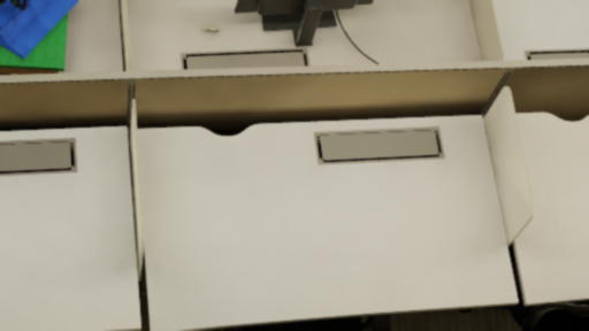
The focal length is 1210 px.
* **the surface at x=314, y=282 depth (from camera) (cm):** 438
* **viewer distance to the surface at x=390, y=202 (cm):** 456
* **distance from the surface at x=346, y=308 to the surface at x=356, y=137 (cm):** 69
* **distance the surface at x=314, y=282 to the surface at x=168, y=28 (cm):** 113
* **distance the surface at x=390, y=202 to the surface at x=20, y=158 (cm):** 138
* **the surface at x=20, y=158 range from camera (cm):** 437
* **depth of the surface at x=356, y=137 (cm):** 465
